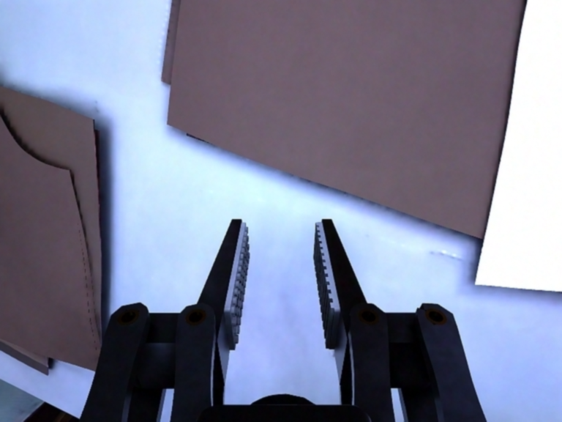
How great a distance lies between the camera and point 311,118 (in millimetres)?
232

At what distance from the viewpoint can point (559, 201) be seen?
0.676 feet

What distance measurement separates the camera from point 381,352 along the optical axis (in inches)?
3.26

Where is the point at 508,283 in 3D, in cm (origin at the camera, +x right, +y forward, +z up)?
(17.0, 23.1, -5.4)

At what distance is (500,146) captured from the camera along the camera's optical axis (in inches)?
8.12

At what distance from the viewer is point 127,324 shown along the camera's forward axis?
0.09 meters

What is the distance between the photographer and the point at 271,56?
8.87 inches

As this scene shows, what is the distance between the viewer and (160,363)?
9.5 centimetres

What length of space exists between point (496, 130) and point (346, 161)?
0.324ft

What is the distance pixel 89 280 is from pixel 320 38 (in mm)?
334

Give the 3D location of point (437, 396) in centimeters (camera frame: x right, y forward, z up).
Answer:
(3.8, 7.5, -4.5)

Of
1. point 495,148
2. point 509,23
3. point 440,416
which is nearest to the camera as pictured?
point 440,416

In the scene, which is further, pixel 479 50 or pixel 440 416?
pixel 479 50

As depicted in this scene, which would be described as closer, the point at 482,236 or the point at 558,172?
the point at 558,172

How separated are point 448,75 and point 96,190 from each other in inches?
12.04

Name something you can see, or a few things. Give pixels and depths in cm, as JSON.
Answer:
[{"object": "brown garment panel", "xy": [42, 135], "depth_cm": 29.7}]

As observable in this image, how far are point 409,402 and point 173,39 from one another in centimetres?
27.6

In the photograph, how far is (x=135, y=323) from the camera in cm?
9.1
